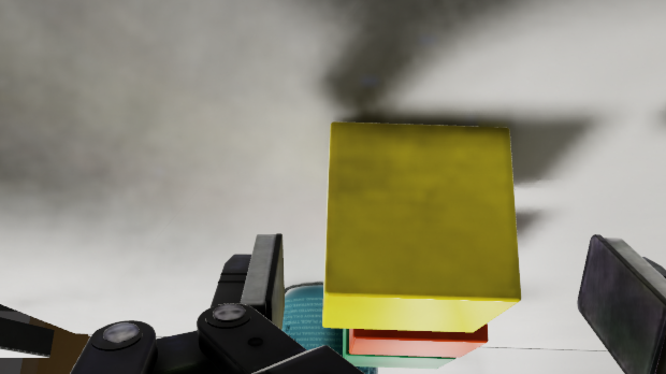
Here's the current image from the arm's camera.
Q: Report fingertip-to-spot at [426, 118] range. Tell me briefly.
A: The gap is 1.4 in.
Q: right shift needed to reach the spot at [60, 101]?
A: No
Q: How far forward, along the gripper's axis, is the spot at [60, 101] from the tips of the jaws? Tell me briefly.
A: Roughly 0.5 in ahead of the tips.
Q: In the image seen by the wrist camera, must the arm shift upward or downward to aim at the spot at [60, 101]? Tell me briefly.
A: Needs to go up.
